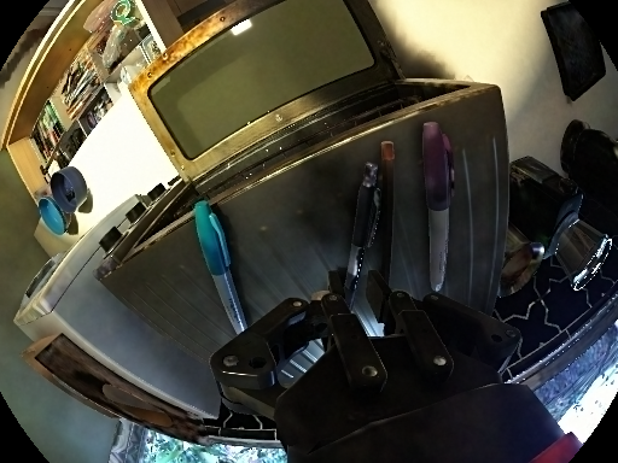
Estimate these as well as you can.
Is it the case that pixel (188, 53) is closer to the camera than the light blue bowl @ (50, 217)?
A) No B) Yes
B)

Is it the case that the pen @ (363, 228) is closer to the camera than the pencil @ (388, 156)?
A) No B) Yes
A)

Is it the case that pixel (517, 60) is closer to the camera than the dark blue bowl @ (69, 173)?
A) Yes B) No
A)

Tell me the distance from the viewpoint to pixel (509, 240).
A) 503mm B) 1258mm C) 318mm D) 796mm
C)

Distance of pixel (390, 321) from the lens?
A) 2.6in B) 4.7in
B)

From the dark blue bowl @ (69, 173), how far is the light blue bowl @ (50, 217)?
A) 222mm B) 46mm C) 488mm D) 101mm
A)

